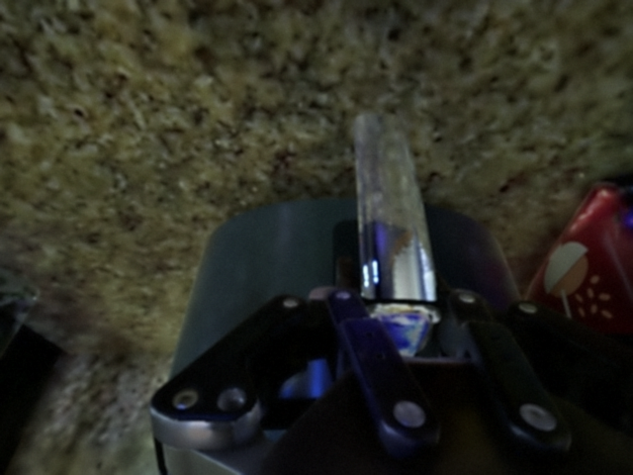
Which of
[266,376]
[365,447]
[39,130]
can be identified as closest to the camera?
[365,447]

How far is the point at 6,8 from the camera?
0.658 ft

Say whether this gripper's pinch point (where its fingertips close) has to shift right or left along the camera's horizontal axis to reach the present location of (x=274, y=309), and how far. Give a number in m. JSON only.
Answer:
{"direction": "left", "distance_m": 0.045}

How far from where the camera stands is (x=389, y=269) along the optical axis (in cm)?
13.8

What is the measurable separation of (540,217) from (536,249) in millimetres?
49

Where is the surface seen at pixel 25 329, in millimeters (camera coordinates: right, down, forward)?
(-413, 130, 504)

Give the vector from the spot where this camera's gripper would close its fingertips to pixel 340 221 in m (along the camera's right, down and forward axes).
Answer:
(-0.014, -0.030, 0.079)

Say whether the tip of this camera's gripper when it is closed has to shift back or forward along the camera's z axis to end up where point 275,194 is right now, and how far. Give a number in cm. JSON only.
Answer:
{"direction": "forward", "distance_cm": 13.0}

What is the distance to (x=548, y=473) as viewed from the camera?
0.216 feet

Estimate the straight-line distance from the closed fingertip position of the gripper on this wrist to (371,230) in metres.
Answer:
0.03

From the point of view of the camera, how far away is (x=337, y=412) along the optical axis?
3.07 inches

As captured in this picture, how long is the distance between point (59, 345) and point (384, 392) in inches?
25.31

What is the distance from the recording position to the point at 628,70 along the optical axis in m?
0.22

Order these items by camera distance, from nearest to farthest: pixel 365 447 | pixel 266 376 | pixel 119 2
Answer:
pixel 365 447 → pixel 266 376 → pixel 119 2

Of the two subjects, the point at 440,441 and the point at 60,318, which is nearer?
the point at 440,441

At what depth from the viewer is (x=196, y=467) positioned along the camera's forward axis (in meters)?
0.08

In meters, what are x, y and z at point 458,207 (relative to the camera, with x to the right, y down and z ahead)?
(0.123, -0.026, 0.308)

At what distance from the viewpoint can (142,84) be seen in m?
0.23

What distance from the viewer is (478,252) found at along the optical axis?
25.2 cm

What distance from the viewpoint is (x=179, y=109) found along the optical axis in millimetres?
245

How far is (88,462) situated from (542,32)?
0.65 m

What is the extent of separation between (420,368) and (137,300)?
0.43 m

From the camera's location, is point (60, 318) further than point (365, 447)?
Yes

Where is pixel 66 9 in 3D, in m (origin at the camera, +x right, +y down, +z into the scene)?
(-0.141, -0.129, 0.200)

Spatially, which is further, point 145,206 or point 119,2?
point 145,206

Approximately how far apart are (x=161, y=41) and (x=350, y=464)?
0.779 feet

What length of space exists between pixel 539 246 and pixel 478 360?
31.1 centimetres
